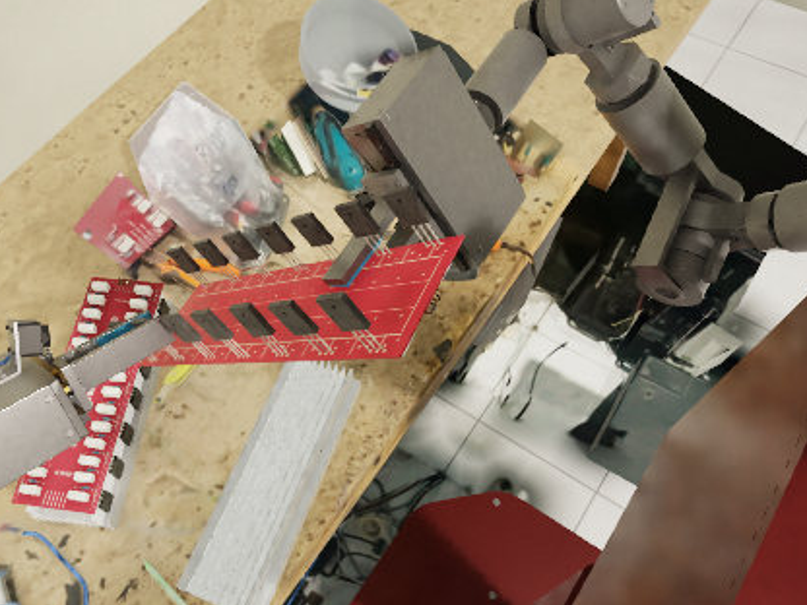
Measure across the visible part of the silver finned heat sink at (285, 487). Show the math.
True size ≈ 10.1 cm
Edges: (234, 465), (314, 500)
Size in pixels = √((314 - 234)² + (500 - 465)²) = 87 px
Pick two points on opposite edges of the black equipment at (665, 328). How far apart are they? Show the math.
True size ≈ 8.4 cm
Edges: (652, 314), (678, 342)
Size in pixels = √((678 - 652)² + (342 - 314)²) = 38 px
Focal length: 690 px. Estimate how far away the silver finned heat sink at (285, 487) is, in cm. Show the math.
Depth = focal length × true size / size in pixels = 690 × 10.1 / 87 = 80.1 cm
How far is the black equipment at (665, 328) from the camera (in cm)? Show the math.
Depth = focal length × true size / size in pixels = 690 × 8.4 / 38 = 152.5 cm
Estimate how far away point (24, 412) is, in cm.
42.7
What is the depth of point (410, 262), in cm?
44.4
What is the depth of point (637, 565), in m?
0.356
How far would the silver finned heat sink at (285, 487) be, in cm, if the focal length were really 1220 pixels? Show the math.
Depth = focal length × true size / size in pixels = 1220 × 10.1 / 87 = 141.6 cm
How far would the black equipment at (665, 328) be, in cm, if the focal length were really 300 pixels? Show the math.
Depth = focal length × true size / size in pixels = 300 × 8.4 / 38 = 66.3 cm
